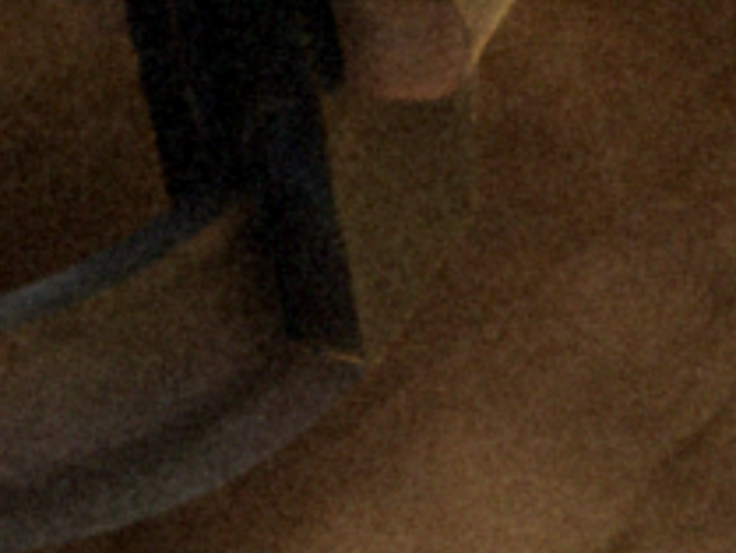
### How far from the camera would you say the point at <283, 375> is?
54.7 centimetres

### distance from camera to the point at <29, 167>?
60.1 centimetres

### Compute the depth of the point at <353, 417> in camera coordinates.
58.3 centimetres

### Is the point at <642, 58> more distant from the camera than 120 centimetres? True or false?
false

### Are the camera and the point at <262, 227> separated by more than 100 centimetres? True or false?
false

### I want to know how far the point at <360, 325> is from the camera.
54.0 centimetres

